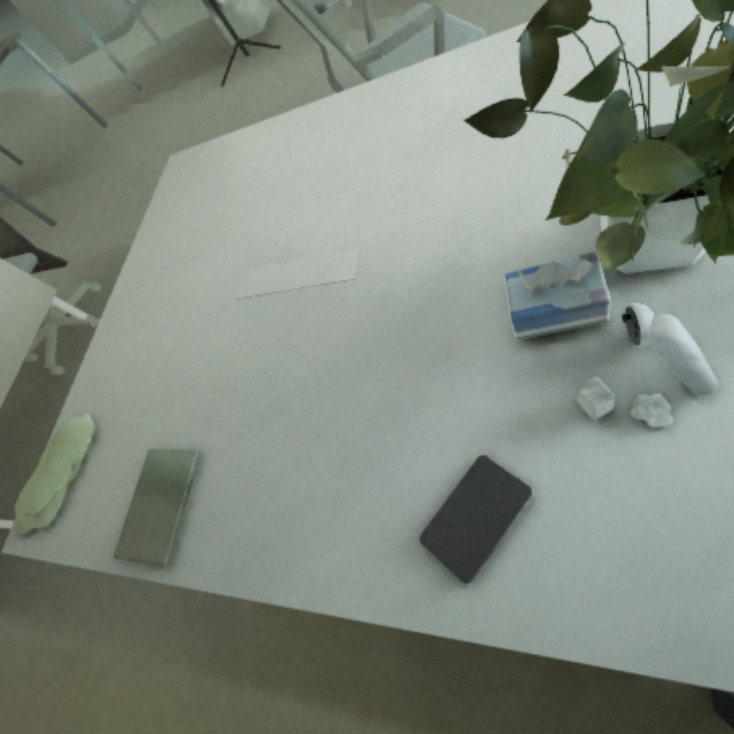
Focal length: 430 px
I wonder if the white hand controller @ (658,334) is further away from the camera than the pale green cloth @ (67,456). Yes or no?
no
Tell me which of the flat grey-green slab @ (164,495) and the black phone @ (465,530) sits nearer to the lens. Use a full sentence.
The flat grey-green slab @ (164,495) and the black phone @ (465,530) differ in depth, and the closer of them is the black phone.
Tell me how far it is between the black phone @ (465,530) and pixel (308,530). Tell me briefly.
From the black phone @ (465,530) to pixel (308,530) it is 241 millimetres.
Is pixel (438,198) farther from the camera than the green potted plant @ (661,179), or is it the other way around? Use a full sentence.
Of pixel (438,198) and the green potted plant @ (661,179), the more distant from the viewpoint is pixel (438,198).
